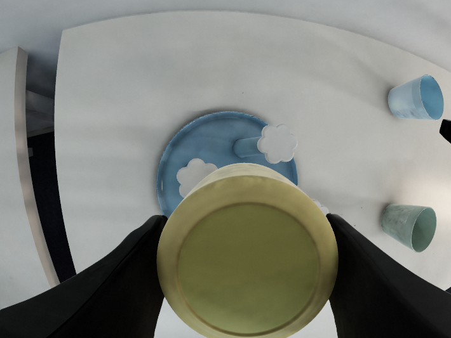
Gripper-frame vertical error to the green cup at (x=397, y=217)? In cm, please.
13.6 centimetres down.
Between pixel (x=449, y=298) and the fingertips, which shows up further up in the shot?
The fingertips.
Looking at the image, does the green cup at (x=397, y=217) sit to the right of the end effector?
Yes.
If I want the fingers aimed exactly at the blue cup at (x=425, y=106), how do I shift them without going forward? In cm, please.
31.8 centimetres to the right, 4.1 centimetres up.
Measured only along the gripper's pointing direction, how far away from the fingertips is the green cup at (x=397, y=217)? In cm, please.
~20.4 centimetres.
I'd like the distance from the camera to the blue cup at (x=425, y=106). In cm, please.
~32.1 centimetres.
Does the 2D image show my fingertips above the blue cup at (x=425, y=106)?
No.
